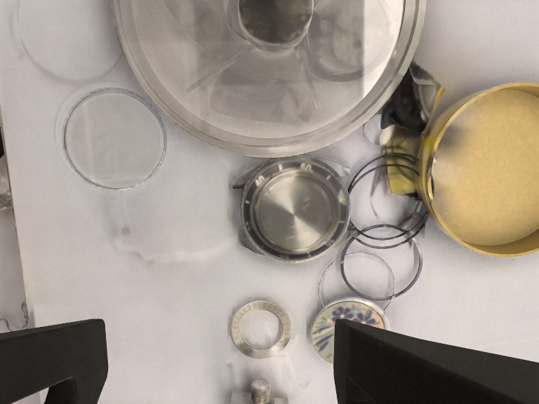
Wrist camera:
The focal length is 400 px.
Determine how far the end effector tips are from the steel watch case at (276, 209). A rough figure will do. -> 5 cm
Determine how far the end effector tips are from the flat ring at (250, 305). A rough figure will do. -> 6 cm
Determine how far the end effector tips are from the clear watch crystal at (128, 132). A rough figure will do. -> 8 cm
Determine how far the end effector tips are from the dark gasket at (347, 244). A rough figure will do. -> 7 cm
Determine how far the end effector tips are from the surface at (530, 140). A rough figure will do. -> 13 cm
Determine how far the end effector tips are from the surface at (439, 177). A rough figure will do. -> 10 cm
teleop check: sideways distance from claw to the surface at (424, 202)? A rough figure will do. -> right: 7 cm
Give me the range from the camera to the surface at (424, 202). A rough figure will do. -> 14 cm
